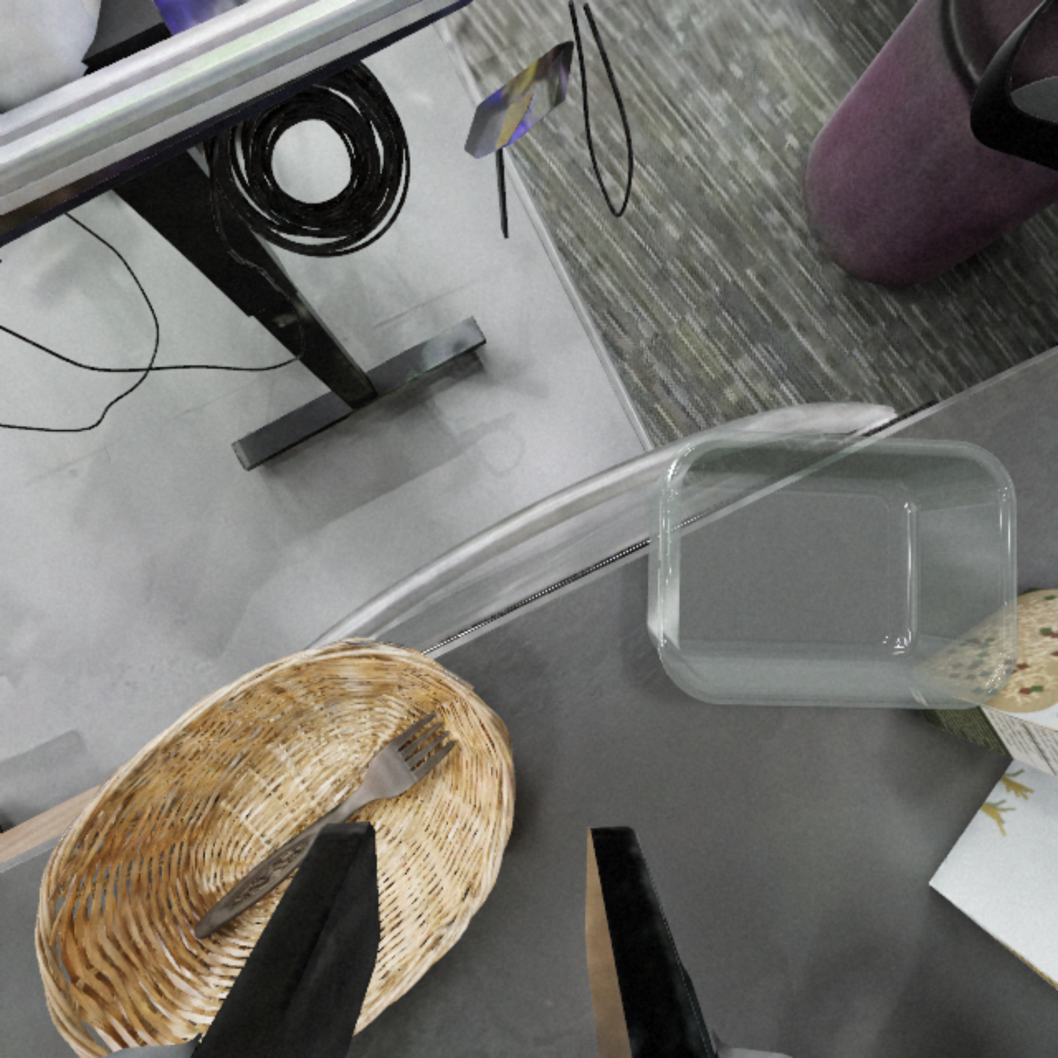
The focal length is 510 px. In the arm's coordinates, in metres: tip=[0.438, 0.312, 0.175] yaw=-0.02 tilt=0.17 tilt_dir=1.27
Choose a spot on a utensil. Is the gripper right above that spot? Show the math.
Utensil: at (273, 872)
Going straight down, the gripper lands at: (499, 633)
Offset right in the image ≈ -0.116 m
Offset up in the image ≈ -0.118 m
Image right, in the arm's axes = (cos(yaw), sin(yaw)) = (cos(-0.02), sin(-0.02)) = (1.000, -0.020)
Image up, in the arm's axes = (-sin(yaw), cos(yaw)) = (0.020, 1.000)
Move = offset right × image right + offset up × image up = -0.116 × (1.000, -0.020) + (-0.118) × (0.020, 1.000) = (-0.118, -0.116) m
Target = tip + move = (0.438, 0.312) + (-0.118, -0.116) = (0.320, 0.196) m
Distance to move = √((-0.118)² + (-0.116)²) = 0.165 m
Lined up (within 0.02 m)? 0.165 ≥ 0.02, so no
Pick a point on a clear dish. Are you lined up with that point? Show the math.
Clear dish: at (736, 564)
Going straight down, the gripper lands at: (499, 633)
Offset right in the image ≈ 0.136 m
Offset up in the image ≈ 0.040 m
Image right, in the arm's axes = (cos(yaw), sin(yaw)) = (cos(-0.02), sin(-0.02)) = (1.000, -0.020)
Image up, in the arm's axes = (-sin(yaw), cos(yaw)) = (0.020, 1.000)
Move = offset right × image right + offset up × image up = 0.136 × (1.000, -0.020) + 0.040 × (0.020, 1.000) = (0.137, 0.037) m
Target = tip + move = (0.438, 0.312) + (0.137, 0.037) = (0.575, 0.349) m
Distance to move = √(0.137² + 0.037²) = 0.142 m
Lined up (within 0.02 m)? 0.142 ≥ 0.02, so no
